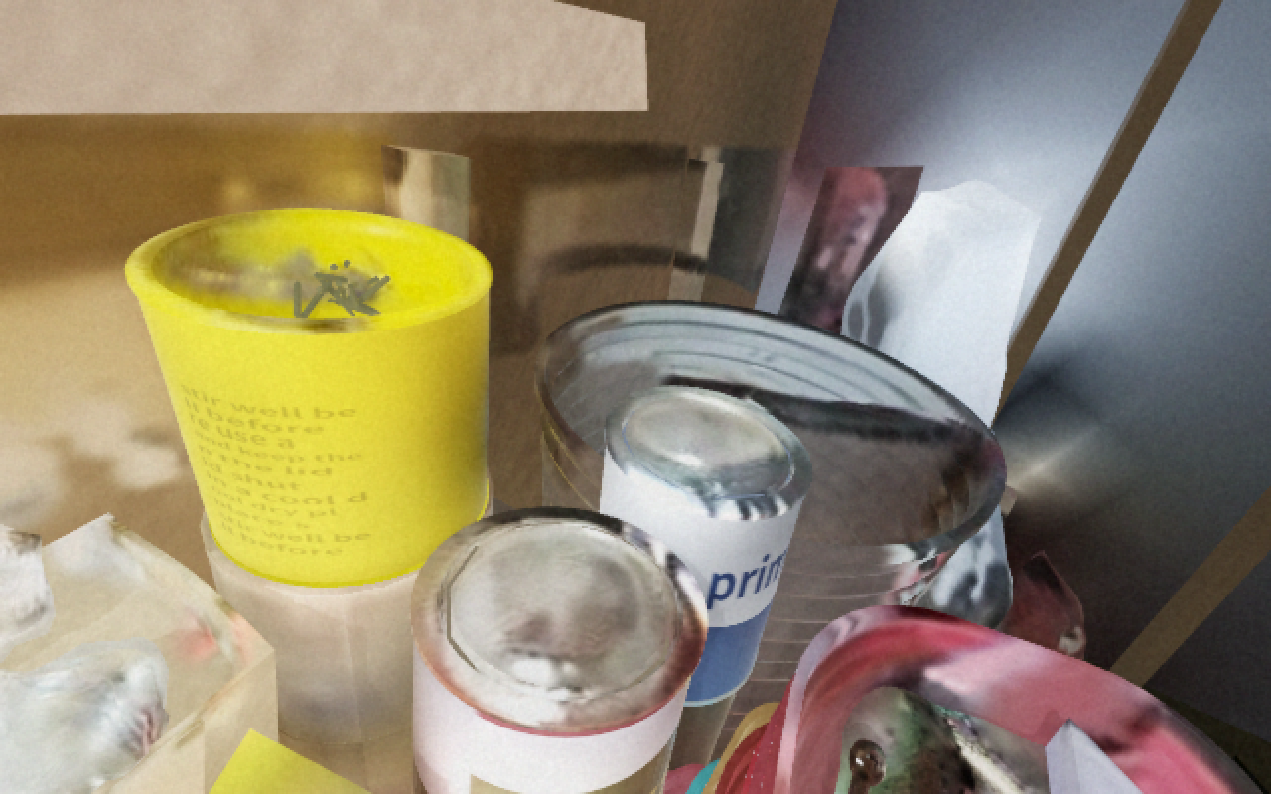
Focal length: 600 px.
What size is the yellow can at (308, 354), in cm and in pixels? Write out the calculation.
True span: about 20.5 cm
Edge pixels: (308, 208), (308, 587)
Span in pixels = 587 - 208 = 379 px
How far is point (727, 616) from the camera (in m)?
0.27
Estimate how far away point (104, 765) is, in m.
0.19
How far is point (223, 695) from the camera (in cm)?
22.5
